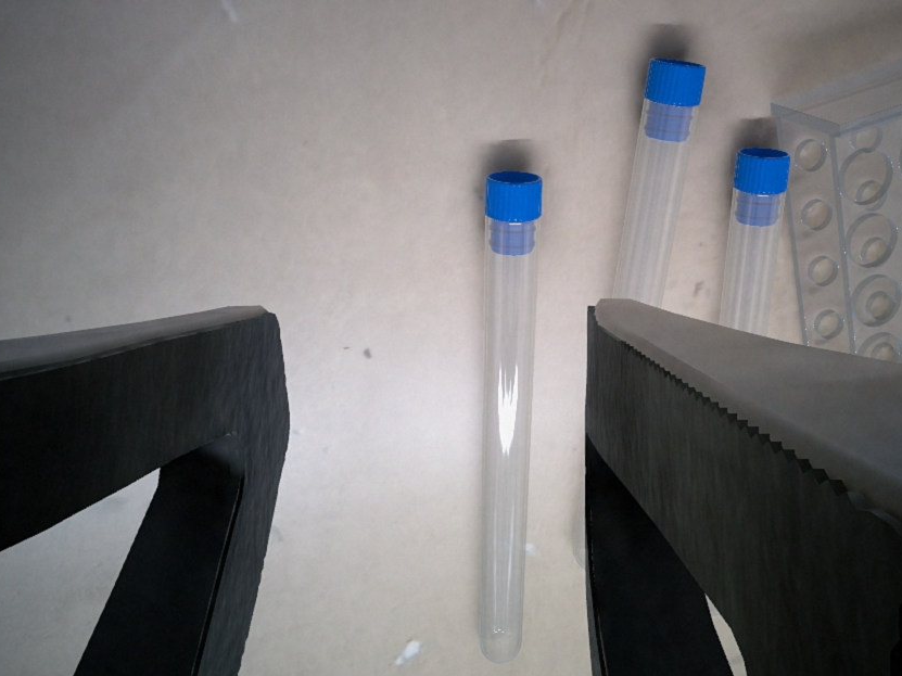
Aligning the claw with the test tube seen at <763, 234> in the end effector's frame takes 8cm right and 6cm down.
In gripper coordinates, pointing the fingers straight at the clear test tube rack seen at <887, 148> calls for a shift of 11cm right and 3cm down.
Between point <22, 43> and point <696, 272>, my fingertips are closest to point <22, 43>.
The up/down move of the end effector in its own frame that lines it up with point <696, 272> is 7cm down.
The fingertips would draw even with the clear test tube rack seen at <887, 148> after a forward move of 19cm.
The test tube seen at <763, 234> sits 22cm from the gripper's fingertips.
